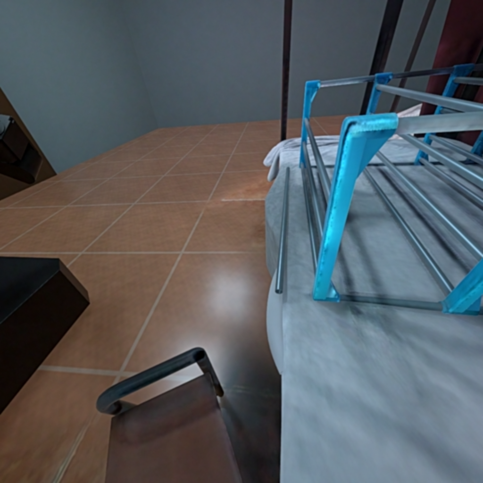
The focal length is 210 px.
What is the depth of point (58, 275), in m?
0.758
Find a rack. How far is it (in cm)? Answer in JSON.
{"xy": [281, 249], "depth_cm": 40.3}
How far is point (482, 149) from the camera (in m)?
0.629
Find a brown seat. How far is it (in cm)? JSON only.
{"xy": [199, 453], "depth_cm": 27.5}
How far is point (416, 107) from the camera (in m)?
1.057
